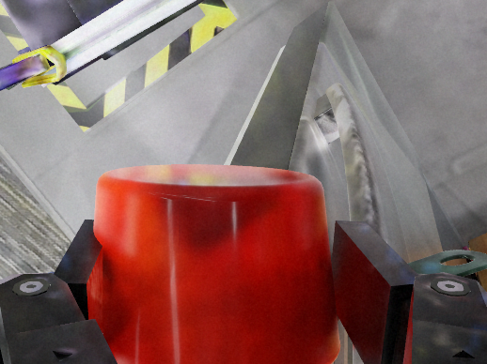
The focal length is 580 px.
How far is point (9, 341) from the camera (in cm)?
7.0
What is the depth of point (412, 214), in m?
0.814
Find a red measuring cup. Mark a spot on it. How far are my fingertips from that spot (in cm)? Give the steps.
Where the fingertips would meet: at (221, 252), depth ≈ 14.4 cm
Red measuring cup: at (194, 234), depth ≈ 10.9 cm
Forward = object depth - fingertip depth = 10.9 - 14.4 = -3.5 cm
Right of the fingertips ≈ -0.7 cm
Down from the fingertips ≈ -0.6 cm
Distance = sqrt(forward^2 + right^2 + down^2) = sqrt((-3.5)^2 + (-0.7)^2 + (-0.6)^2) = 3.6 cm
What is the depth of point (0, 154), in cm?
159.7
